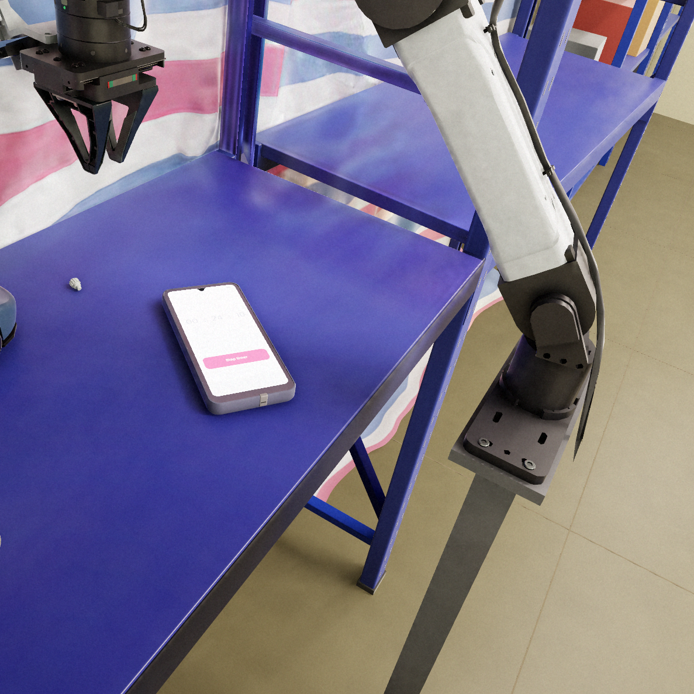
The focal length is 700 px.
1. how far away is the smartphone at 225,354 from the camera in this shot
approximately 61.5 centimeters
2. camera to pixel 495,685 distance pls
approximately 121.7 centimeters
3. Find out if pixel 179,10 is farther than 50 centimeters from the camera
yes
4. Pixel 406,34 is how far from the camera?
approximately 45.9 centimeters
